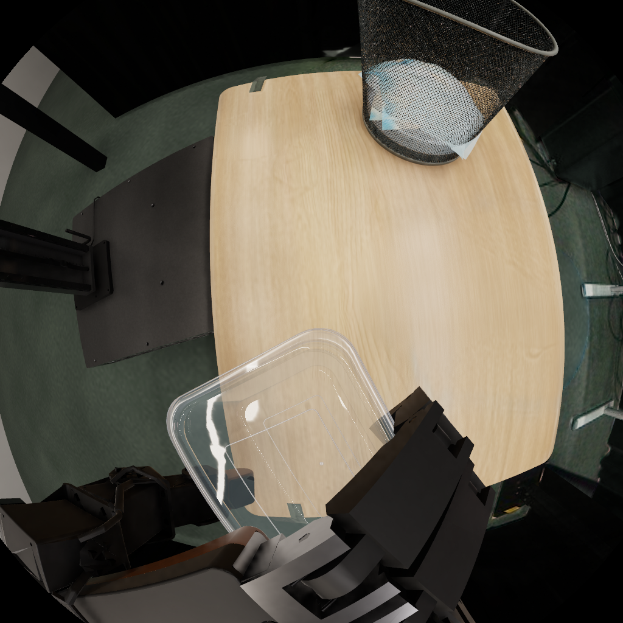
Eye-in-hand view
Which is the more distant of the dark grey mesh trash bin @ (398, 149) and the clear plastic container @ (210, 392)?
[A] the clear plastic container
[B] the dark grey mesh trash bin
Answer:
[B]
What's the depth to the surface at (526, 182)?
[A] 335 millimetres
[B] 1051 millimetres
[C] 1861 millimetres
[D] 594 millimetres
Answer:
[A]
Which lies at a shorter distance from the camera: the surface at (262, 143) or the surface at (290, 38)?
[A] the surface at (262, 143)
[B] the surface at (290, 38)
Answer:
[A]
